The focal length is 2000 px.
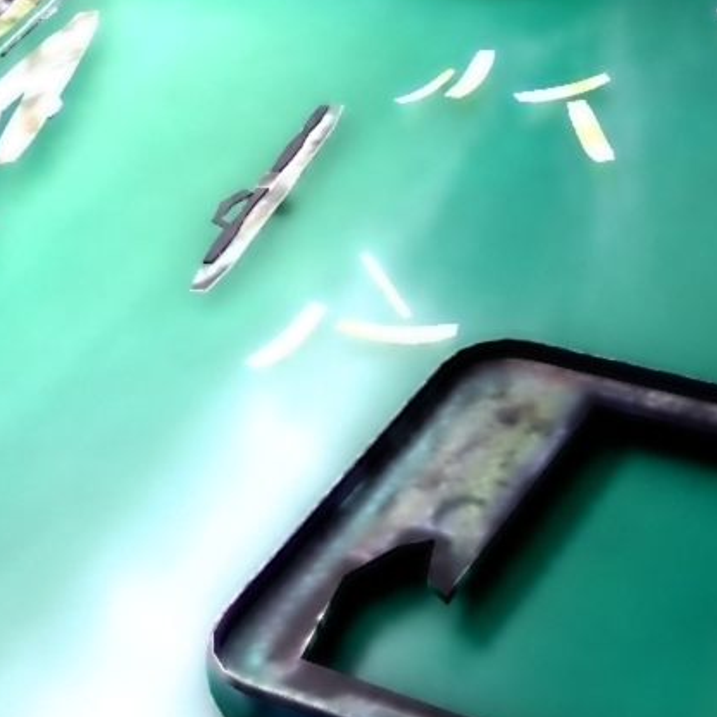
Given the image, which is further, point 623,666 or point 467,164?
point 467,164

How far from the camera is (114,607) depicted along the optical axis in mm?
277

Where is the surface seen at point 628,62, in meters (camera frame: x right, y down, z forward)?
(0.053, -0.058, 0.393)

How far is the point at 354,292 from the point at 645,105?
0.078 meters

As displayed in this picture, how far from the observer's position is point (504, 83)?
39.1 cm

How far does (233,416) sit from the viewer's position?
31.1cm

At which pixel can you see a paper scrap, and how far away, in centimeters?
(592, 143), 36.4 centimeters

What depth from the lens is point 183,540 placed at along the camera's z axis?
0.287 metres

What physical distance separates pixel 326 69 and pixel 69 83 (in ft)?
0.177

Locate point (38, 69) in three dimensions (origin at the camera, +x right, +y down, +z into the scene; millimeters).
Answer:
(-65, -58, 406)

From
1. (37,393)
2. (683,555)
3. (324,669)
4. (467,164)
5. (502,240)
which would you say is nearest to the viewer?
(324,669)

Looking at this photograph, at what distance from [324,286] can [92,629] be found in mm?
86

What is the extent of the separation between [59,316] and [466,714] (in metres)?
0.120

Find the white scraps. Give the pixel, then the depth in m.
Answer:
(347, 326), 0.323 m

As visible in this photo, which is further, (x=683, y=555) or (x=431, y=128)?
(x=431, y=128)

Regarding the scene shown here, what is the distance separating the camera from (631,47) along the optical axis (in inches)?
15.66

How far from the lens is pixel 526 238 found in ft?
1.126

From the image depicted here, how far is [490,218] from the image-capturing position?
350 millimetres

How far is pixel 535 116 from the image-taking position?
0.379 meters
